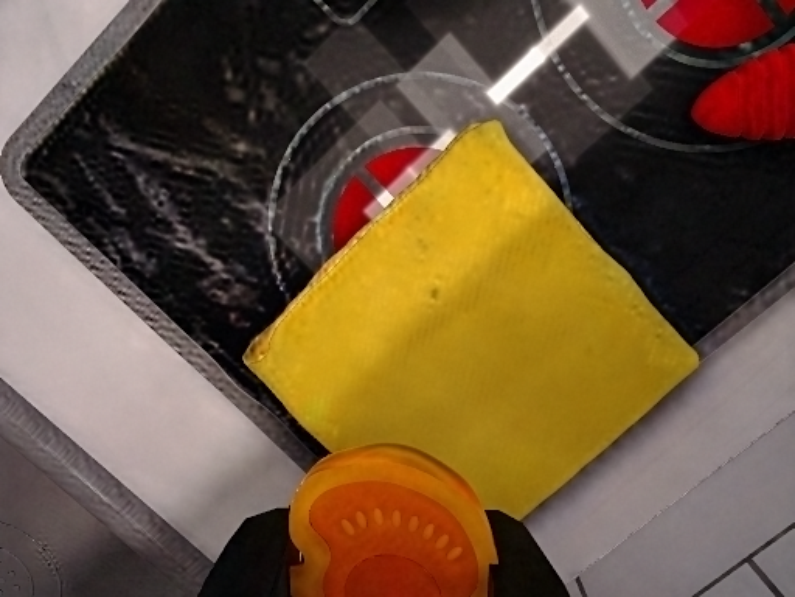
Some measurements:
Query: Measure the gap from the fingertips to the yellow cloth located at (458, 296). In cm, please.
Result: 7.4 cm
